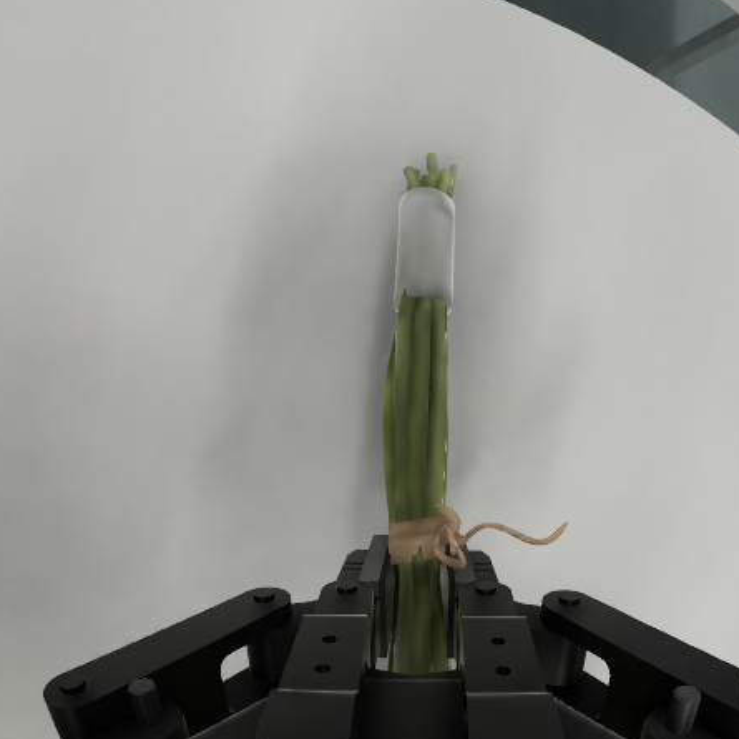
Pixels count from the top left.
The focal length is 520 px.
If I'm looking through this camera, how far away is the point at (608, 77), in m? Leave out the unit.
0.204

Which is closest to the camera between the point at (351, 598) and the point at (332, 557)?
point at (351, 598)

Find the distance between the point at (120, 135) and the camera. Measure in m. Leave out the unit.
0.172

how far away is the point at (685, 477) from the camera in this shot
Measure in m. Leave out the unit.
0.220

